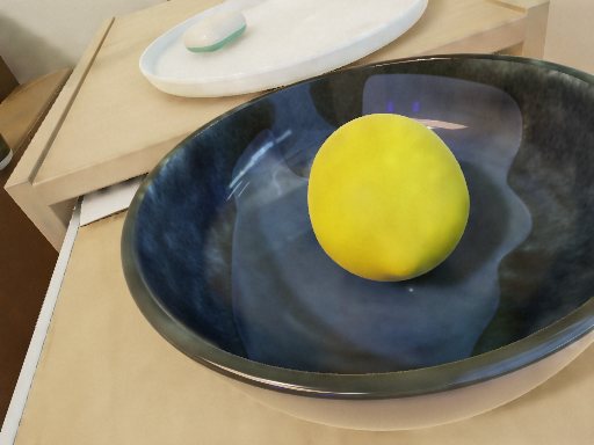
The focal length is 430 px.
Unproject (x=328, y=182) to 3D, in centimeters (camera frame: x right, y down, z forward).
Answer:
(1.1, -1.4, 15.3)

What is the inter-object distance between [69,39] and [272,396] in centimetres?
82.0

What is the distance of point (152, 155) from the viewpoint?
0.968 feet

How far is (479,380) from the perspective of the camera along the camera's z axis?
3.37 inches

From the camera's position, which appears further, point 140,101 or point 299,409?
point 140,101

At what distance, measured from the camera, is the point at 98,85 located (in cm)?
43.1

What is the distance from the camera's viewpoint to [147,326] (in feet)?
0.696

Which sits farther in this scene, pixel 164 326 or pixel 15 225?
pixel 15 225

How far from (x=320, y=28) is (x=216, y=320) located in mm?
288

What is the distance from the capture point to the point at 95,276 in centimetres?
25.4

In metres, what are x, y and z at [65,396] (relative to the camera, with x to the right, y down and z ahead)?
(-0.104, 0.078, 0.191)

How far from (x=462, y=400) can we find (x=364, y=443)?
6.5cm

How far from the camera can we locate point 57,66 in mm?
752

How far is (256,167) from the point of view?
0.235 metres

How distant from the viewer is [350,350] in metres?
0.159

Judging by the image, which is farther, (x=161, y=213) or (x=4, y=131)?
(x=4, y=131)

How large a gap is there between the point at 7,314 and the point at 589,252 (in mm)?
416
